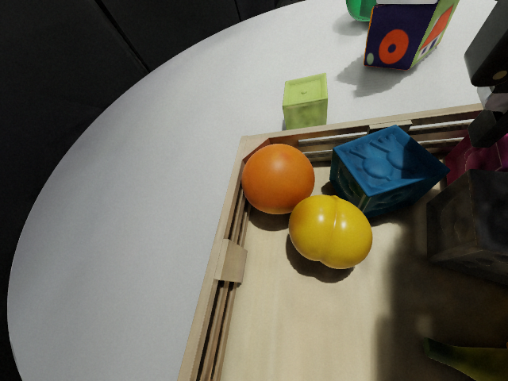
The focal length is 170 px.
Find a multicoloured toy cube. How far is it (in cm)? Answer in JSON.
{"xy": [393, 25], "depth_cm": 22.1}
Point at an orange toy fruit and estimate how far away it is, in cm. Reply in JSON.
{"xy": [284, 171], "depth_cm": 13.9}
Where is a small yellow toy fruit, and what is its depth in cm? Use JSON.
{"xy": [322, 233], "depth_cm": 11.3}
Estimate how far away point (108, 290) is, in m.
0.213
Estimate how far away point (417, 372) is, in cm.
10.6
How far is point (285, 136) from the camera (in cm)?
18.1
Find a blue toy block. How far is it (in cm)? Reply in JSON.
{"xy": [363, 181], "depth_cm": 12.6}
